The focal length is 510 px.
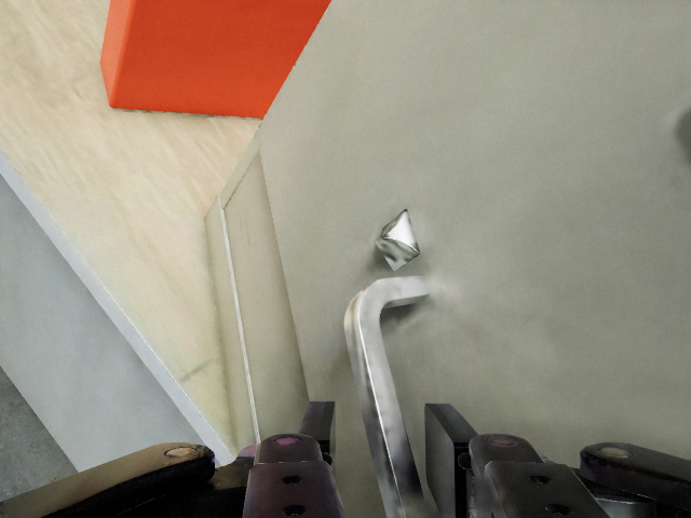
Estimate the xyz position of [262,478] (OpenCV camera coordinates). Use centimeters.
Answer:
(-1.1, 2.9, 6.7)

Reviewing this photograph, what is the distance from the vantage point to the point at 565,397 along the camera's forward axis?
0.123 metres

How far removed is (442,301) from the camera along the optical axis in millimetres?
158

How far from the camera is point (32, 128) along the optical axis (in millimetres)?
357

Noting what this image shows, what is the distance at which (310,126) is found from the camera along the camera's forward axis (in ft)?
0.757

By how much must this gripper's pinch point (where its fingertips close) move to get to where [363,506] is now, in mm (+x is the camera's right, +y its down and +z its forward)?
(-3, 44, 54)

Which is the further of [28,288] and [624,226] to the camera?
[28,288]

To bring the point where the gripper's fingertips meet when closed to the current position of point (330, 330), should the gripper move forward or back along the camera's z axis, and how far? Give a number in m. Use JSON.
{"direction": "forward", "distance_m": 0.075}

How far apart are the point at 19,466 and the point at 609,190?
3.877 feet

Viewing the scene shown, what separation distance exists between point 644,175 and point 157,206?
339mm

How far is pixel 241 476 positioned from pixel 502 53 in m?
0.122

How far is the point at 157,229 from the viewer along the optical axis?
371 millimetres

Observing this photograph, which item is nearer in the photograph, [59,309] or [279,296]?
[279,296]

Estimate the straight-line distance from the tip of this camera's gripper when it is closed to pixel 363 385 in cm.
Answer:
1.6

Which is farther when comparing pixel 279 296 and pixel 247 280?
pixel 247 280

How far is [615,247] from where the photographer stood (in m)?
0.112

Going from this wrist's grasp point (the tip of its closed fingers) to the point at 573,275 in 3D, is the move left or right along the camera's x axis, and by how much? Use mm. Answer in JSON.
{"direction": "right", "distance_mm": 44}

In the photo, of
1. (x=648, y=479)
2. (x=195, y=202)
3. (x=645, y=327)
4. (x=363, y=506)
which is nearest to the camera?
(x=648, y=479)

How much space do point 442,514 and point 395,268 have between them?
81 millimetres

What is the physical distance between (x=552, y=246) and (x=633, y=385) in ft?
0.118

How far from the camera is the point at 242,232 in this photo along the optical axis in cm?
32.6

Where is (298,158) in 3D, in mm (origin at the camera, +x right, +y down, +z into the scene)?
(-22, -47, 241)

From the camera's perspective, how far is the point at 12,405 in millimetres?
1019

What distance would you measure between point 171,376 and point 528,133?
0.278 meters

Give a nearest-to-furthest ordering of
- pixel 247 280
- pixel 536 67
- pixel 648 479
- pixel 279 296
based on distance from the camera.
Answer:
pixel 648 479 < pixel 536 67 < pixel 279 296 < pixel 247 280

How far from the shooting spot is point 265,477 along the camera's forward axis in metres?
0.068

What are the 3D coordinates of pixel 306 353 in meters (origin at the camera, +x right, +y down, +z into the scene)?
(-0.018, 0.043, 0.234)
